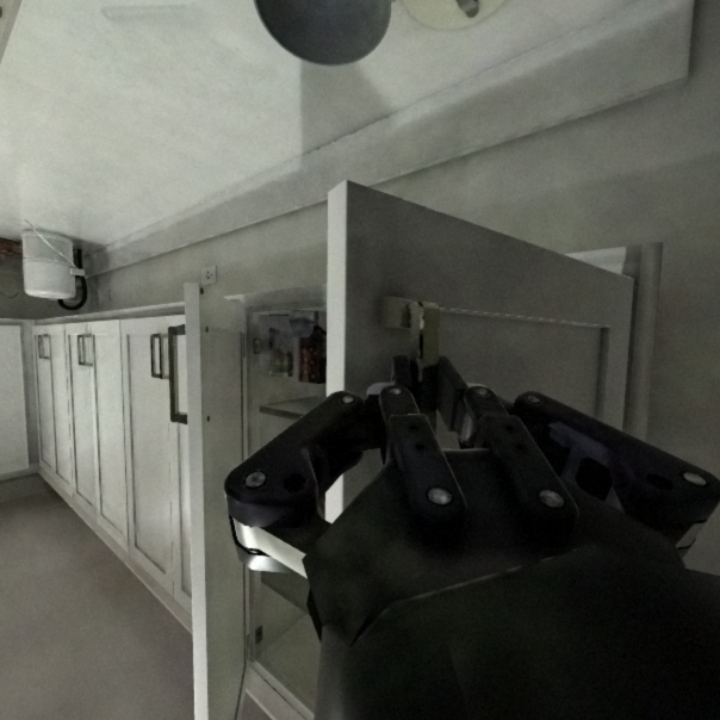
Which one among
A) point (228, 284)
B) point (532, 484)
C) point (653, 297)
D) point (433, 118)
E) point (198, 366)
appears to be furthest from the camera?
point (228, 284)

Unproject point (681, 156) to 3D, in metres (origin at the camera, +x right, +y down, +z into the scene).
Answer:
(0.558, -0.351, 0.582)

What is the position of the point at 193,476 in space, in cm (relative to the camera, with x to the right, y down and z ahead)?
(-23.6, 16.7, 47.3)

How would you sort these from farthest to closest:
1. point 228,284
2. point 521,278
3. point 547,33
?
point 228,284
point 547,33
point 521,278

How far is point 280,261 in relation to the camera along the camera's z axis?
1226 millimetres

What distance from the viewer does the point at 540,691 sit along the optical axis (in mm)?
31

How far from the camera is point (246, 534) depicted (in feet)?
0.277

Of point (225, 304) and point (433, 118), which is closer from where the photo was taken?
point (225, 304)

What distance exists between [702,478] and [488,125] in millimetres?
891

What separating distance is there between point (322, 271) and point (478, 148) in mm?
547

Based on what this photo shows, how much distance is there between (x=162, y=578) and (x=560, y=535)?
1.506 meters

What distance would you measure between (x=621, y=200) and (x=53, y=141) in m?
1.552

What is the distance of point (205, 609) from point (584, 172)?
101.6 centimetres

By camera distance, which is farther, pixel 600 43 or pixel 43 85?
pixel 43 85

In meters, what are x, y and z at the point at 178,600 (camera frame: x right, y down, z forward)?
(-0.603, 0.801, 1.094)

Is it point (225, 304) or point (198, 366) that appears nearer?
point (198, 366)

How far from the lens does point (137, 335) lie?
4.042 ft

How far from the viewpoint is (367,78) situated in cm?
78.6

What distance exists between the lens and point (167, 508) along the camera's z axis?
43.95 inches

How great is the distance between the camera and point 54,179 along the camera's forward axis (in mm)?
1323

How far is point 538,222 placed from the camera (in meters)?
0.718

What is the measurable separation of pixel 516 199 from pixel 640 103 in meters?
0.238

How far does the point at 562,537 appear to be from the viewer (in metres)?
0.071
